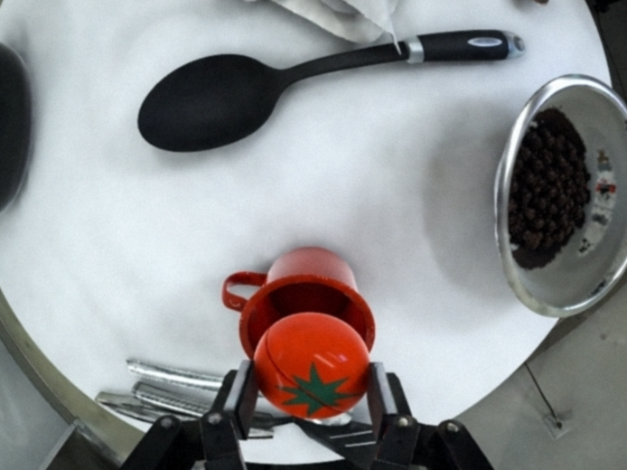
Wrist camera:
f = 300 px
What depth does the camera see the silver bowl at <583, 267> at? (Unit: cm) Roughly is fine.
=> About 21 centimetres.
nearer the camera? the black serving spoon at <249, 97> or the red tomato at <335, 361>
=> The red tomato.
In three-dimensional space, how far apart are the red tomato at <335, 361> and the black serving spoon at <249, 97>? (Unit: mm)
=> About 205 millimetres.
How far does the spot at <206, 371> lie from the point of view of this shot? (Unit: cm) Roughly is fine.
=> About 31 centimetres.
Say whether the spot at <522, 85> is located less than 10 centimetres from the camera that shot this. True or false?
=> False.
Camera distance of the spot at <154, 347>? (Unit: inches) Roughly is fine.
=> About 12 inches.
